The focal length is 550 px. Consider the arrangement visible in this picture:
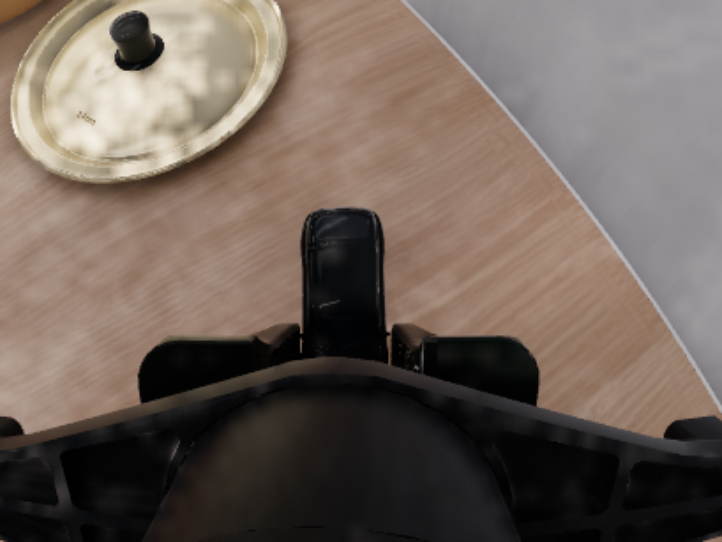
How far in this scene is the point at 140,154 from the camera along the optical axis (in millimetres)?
261

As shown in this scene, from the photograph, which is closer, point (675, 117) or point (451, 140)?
point (675, 117)

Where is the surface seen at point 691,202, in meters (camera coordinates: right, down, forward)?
(0.136, -0.029, 0.199)

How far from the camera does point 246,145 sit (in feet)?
0.878

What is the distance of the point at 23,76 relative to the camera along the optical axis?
27.1 centimetres

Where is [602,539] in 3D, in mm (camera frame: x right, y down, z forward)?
(45, 49, 87)

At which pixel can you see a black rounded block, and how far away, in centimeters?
(334, 325), 16.5 centimeters

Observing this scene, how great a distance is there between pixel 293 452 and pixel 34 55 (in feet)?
1.068

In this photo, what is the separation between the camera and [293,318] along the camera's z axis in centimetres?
23.9

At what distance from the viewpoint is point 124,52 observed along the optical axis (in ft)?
0.847

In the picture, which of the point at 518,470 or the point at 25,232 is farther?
the point at 25,232

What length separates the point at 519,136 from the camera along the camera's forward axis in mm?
278

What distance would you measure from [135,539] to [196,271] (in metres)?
0.164

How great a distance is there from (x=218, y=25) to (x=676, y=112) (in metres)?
0.239

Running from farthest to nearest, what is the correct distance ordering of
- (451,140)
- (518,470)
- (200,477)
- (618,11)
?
(451,140), (618,11), (518,470), (200,477)

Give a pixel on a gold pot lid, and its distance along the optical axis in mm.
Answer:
(92,82), 266 mm

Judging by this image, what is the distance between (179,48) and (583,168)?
221 mm

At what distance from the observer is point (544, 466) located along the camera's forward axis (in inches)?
3.50

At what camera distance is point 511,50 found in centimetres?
25.4
